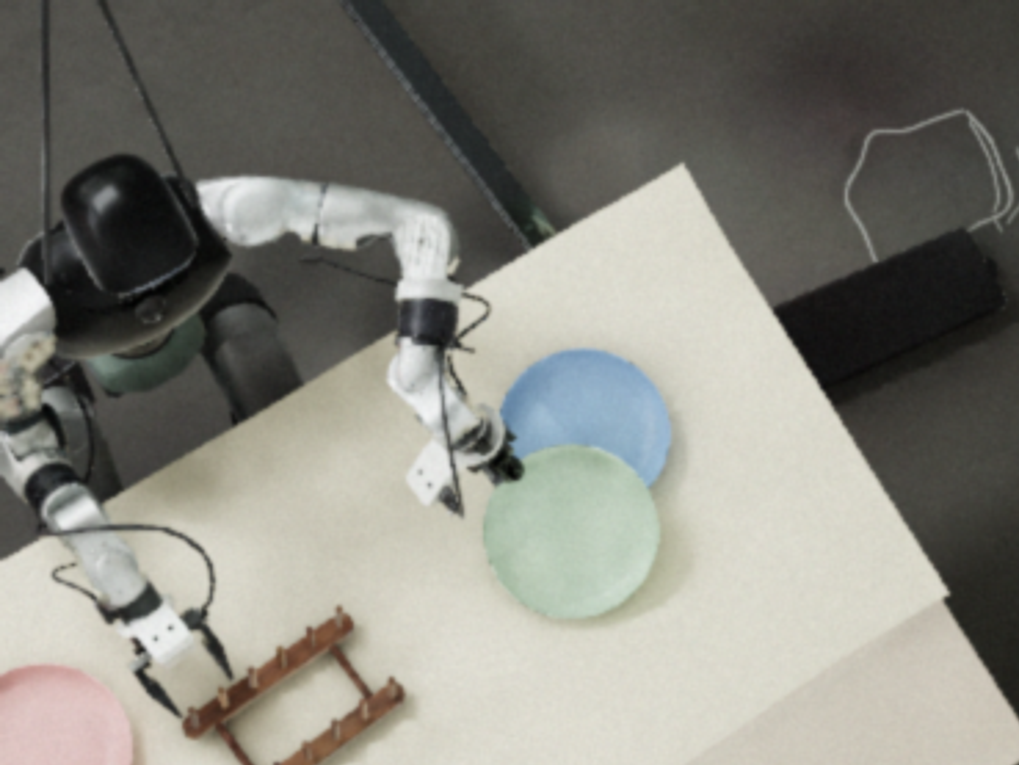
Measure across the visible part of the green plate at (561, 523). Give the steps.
Physical span ≈ 19.1 cm
Edges: (483, 531), (660, 531)
Apparent span = 660 − 483 = 177 px
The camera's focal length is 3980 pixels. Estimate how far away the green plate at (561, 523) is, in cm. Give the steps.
Depth = focal length × physical span / apparent span = 3980 × 19.1 / 177 = 429.5 cm
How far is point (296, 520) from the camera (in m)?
4.35
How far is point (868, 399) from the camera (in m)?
5.25
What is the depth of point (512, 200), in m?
5.15
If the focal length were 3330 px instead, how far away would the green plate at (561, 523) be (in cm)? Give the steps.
Depth = focal length × physical span / apparent span = 3330 × 19.1 / 177 = 359.3 cm
